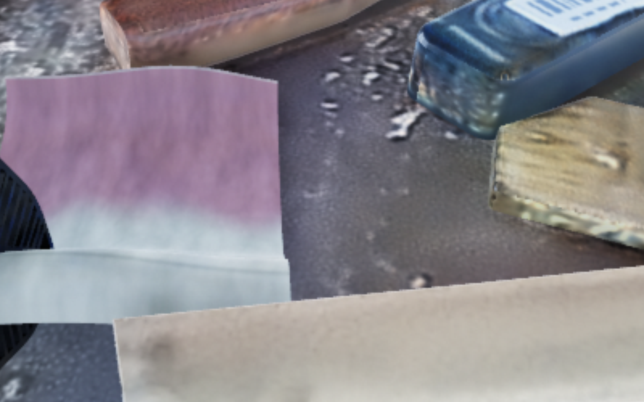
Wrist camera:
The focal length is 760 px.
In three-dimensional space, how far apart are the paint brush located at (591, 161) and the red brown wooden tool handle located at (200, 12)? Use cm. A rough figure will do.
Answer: 14 cm
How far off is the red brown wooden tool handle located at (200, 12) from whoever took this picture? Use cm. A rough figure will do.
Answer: 27 cm
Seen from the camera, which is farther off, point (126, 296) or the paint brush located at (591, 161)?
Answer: the paint brush located at (591, 161)
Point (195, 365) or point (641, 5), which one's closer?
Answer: point (195, 365)
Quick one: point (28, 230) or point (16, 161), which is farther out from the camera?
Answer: point (16, 161)
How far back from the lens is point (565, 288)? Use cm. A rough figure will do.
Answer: 14 cm
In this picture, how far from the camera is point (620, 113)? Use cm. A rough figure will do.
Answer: 27 cm
